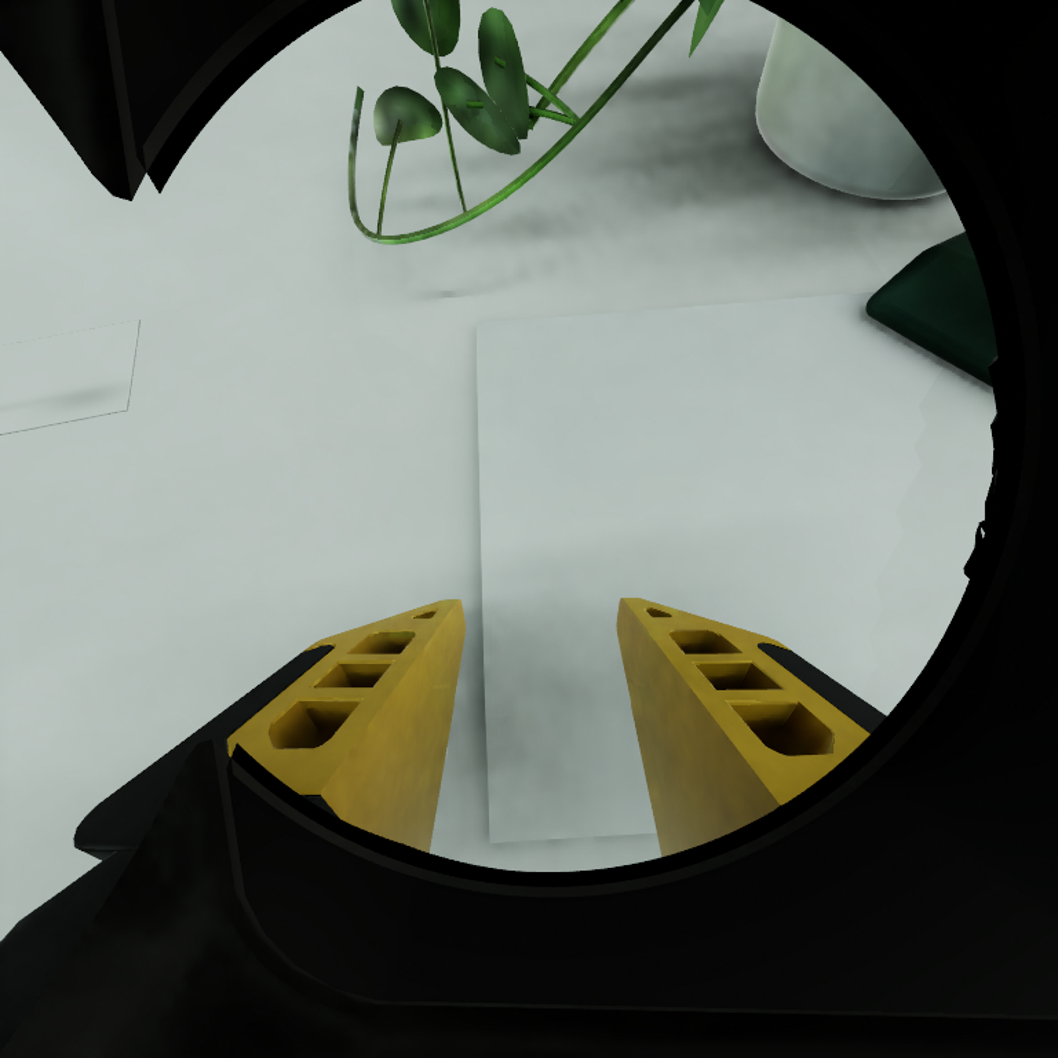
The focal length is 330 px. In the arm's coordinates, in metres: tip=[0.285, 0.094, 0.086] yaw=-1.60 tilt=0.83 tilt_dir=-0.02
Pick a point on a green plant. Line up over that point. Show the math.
Green plant: pixel (416, 117)
Spot straight below the gripper: (539, 614)
Error right in the image ≈ -0.060 m
Error up in the image ≈ 0.253 m
Image right, in the arm's axes = (cos(yaw), sin(yaw)) = (cos(-1.60), sin(-1.60)) = (-0.029, -1.000)
Image up, in the arm's axes = (-sin(yaw), cos(yaw)) = (1.000, -0.029)
Move = error right * image right + error up * image up = -0.060 * (-0.029, -1.000) + 0.253 * (1.000, -0.029) = (0.255, 0.053) m
New position = tip + move = (0.285, 0.094) + (0.255, 0.053) = (0.540, 0.147) m
Length of the move = sqrt(0.255^2 + 0.053^2) = 0.260 m
Lined up before the move (within 0.02 m)? 0.260 >= 0.02, so no
